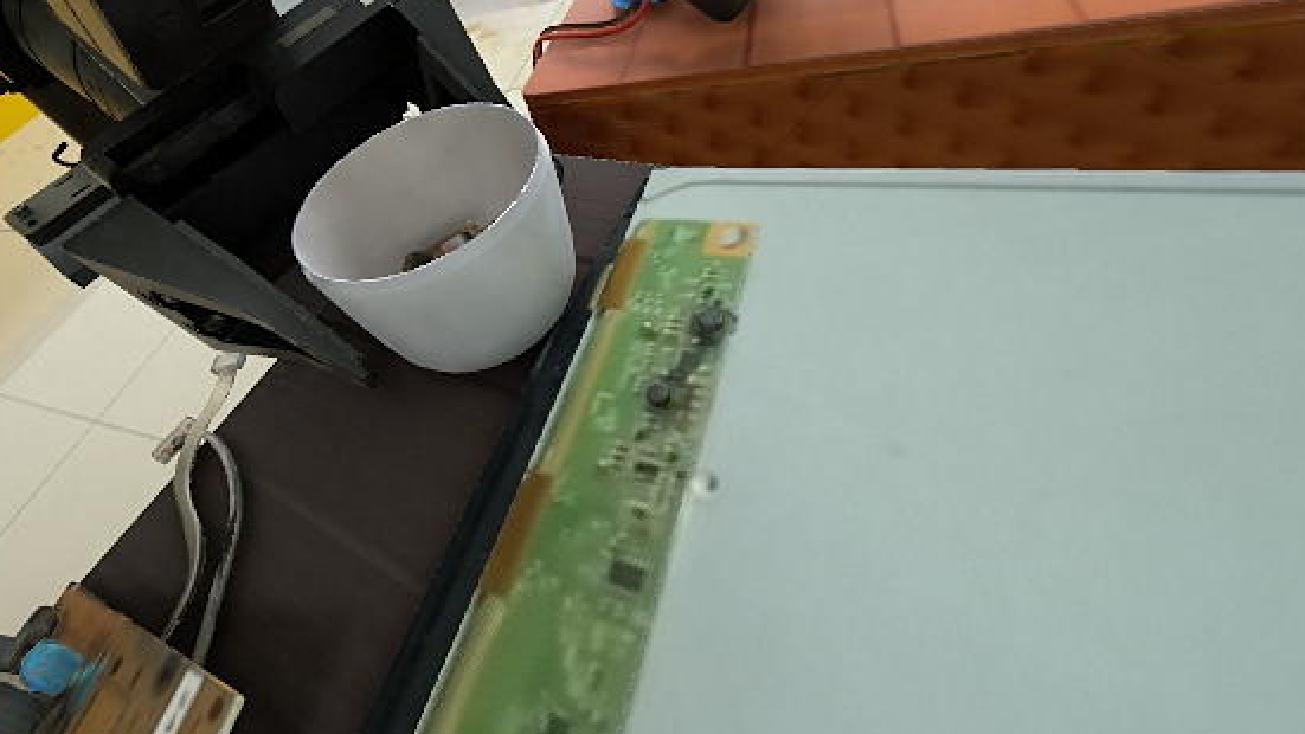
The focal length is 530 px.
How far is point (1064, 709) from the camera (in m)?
0.085
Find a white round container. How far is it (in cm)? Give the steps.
Location: (342, 247)
Endpoints: (395, 123), (478, 371)
Apparent size = sqrt((478 - 395)^2 + (371 - 123)^2) = 262 px
True size ≈ 9.0 cm
Distance from the camera = focal length * true size / apparent size = 530 * 9.0 / 262 = 18.2 cm
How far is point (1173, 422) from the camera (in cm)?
10.5
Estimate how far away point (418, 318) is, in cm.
14.2
